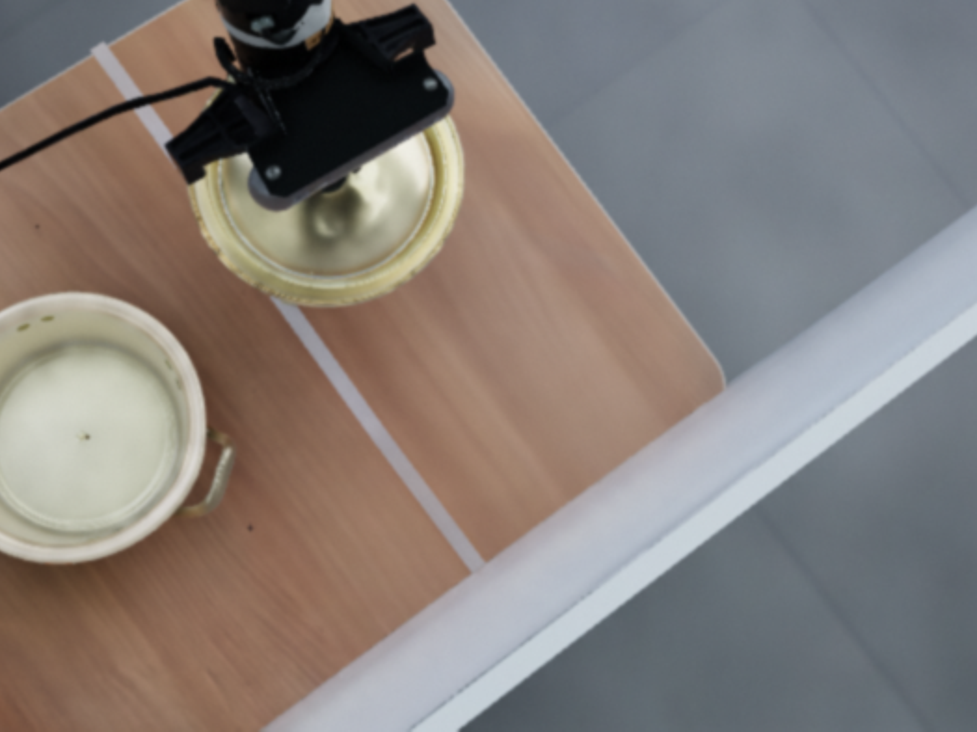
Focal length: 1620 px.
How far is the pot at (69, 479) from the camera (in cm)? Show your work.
True size ≈ 16.2 cm
Edges: (101, 294), (101, 556)
Apparent size = 556 − 294 = 262 px
Depth = focal length × true size ÷ apparent size = 1620 × 16.2 ÷ 262 = 100.2 cm
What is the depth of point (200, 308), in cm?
109.2
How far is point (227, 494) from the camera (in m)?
1.07
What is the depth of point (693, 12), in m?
2.00
